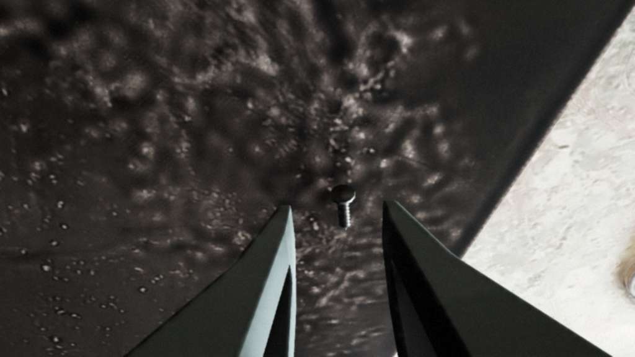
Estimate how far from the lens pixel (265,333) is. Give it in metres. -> 0.074 metres
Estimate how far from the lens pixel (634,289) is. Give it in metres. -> 1.114 metres
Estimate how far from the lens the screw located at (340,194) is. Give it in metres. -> 0.124 metres
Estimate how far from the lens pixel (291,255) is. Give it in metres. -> 0.109 metres
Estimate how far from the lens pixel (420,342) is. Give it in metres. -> 0.098 metres
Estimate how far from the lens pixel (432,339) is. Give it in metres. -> 0.071 metres
